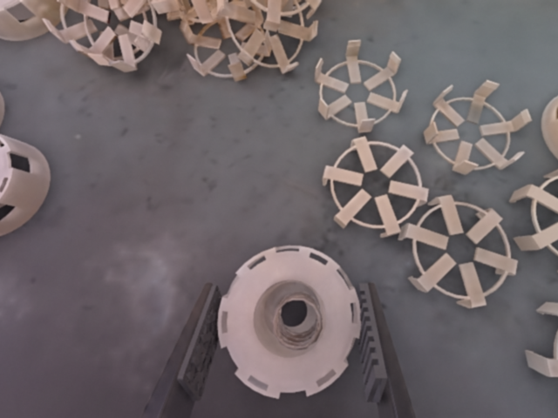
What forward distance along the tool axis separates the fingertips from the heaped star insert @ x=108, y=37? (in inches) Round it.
6 in or so.
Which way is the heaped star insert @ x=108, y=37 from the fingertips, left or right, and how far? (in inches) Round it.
That's 5 in to the left.
